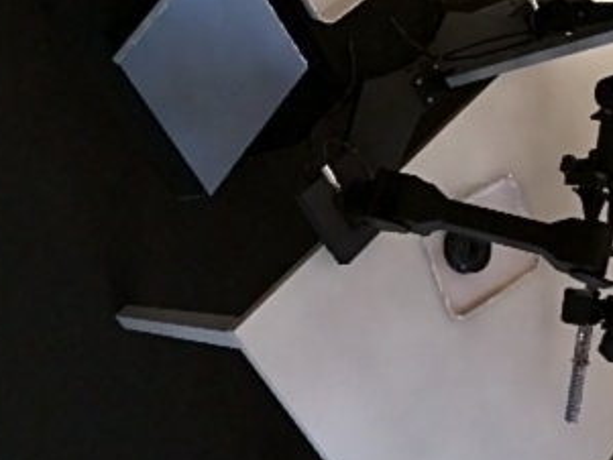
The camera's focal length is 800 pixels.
What's the z-distance of the silver dumbbell bar at (573, 395) from the camera? No need to be exact. Tell me briefly. Maybe 1.5 m.
Depth to the surface at (575, 410), please. No need to be exact. Tell me briefly. It's about 1.5 m away.
is the camera less than 0.6 m away from the surface at (426, 255)
True or false? False
how far away is the surface at (351, 212) from the surface at (497, 420)
No need to be exact. Tell me briefly. Somewhere around 0.5 m.
does the camera sit more than 2.8 m from the surface at (351, 212)
True or false? False
What is the distance between the camera and the surface at (544, 265)? No need to be exact. Tell me briefly. Around 1.6 m.
Depth check: which is nearer the camera, the surface at (420, 212) or the surface at (273, 53)? Tell me briefly. Looks like the surface at (420, 212).
